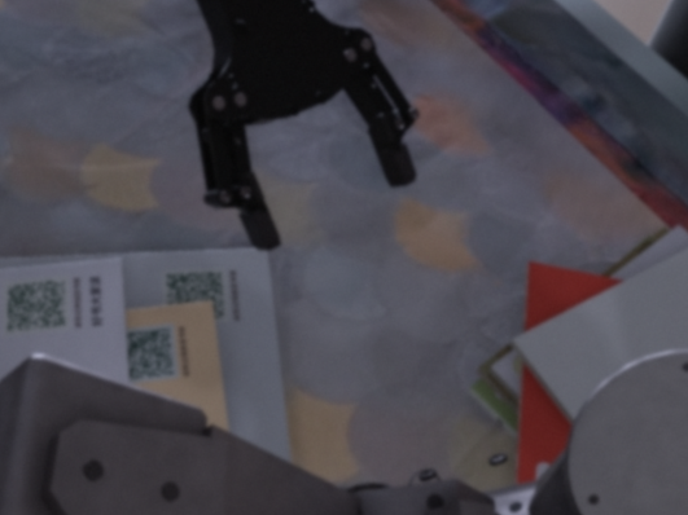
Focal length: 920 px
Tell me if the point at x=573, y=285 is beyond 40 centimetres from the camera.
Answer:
Yep.
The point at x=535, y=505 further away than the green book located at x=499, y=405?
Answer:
Nope.
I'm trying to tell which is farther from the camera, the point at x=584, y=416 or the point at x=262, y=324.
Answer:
It would be the point at x=262, y=324.
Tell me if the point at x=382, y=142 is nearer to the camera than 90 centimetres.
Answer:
Yep.
